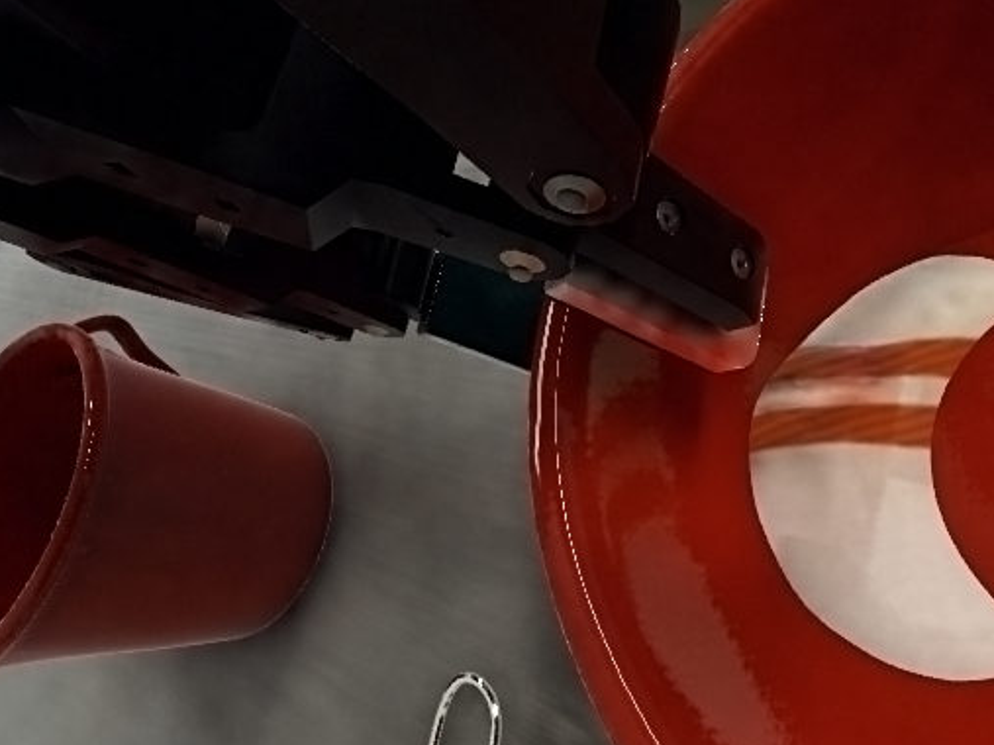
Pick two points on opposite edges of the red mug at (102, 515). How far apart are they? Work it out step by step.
Real size ~ 8.9 cm
Opposite edges: (68, 323), (127, 652)
Size in pixels = sqrt((127 - 68)**2 + (652 - 323)**2) = 334 px
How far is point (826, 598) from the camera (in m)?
0.108
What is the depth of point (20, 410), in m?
0.184
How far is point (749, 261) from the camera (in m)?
0.083
